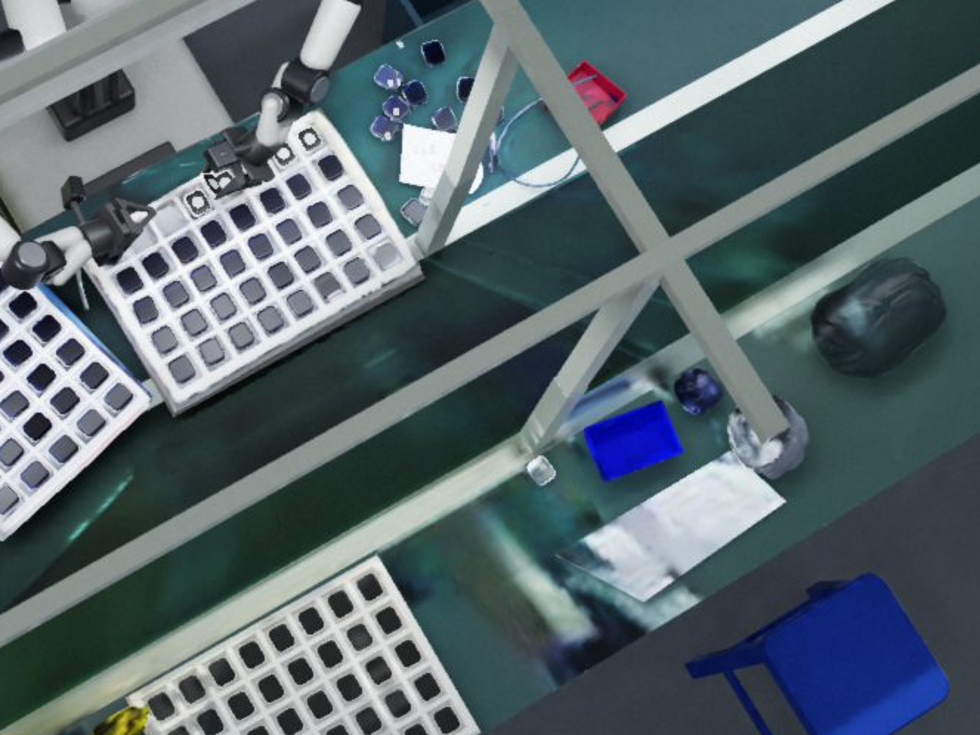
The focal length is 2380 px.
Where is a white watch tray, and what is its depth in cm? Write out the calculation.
Position in the image: (163, 227)
Opposite edges: (124, 331), (373, 185)
Size in the image = sqrt((373 - 124)^2 + (331 - 185)^2) = 289 px
Real size: about 49.7 cm
Distance from the camera = focal length * real size / size in the image = 2380 * 49.7 / 289 = 409.3 cm
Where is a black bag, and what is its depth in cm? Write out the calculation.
Position in the image: (871, 303)
Opposite edges: (821, 358), (932, 281)
Size in the image = sqrt((932 - 821)^2 + (358 - 281)^2) = 135 px
Real size: about 24.2 cm
Distance from the camera = focal length * real size / size in the image = 2380 * 24.2 / 135 = 426.6 cm
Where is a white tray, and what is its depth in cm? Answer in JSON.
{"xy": [16, 518], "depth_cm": 384.2}
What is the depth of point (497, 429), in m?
4.056
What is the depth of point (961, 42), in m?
4.361
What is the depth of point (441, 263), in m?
4.129
